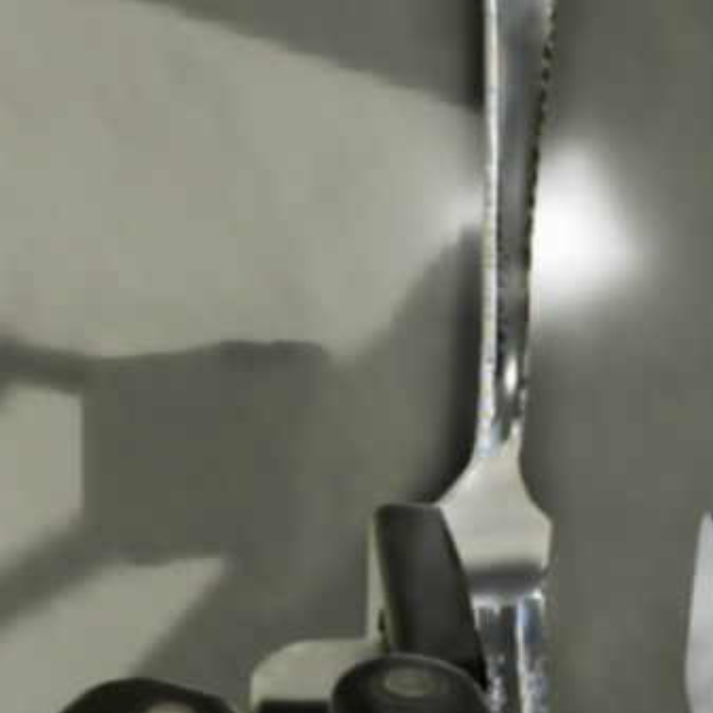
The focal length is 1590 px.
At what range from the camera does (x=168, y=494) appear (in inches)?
8.84

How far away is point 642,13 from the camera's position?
223mm

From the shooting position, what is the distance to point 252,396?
0.734 feet

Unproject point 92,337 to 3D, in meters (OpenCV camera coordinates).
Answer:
(-0.036, -0.003, 0.214)

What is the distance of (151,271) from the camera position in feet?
0.702

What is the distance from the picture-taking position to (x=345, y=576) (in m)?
0.237

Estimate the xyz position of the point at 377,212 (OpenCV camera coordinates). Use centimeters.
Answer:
(0.3, -2.0, 22.1)

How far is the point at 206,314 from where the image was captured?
0.218 metres

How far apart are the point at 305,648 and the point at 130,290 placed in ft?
0.281

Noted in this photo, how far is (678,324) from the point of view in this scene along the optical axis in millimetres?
240

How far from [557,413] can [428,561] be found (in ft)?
0.297

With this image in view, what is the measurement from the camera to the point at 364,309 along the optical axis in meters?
0.225

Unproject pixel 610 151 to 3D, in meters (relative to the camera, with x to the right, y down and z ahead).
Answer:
(0.036, -0.029, 0.228)

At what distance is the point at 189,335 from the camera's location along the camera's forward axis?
0.218 meters
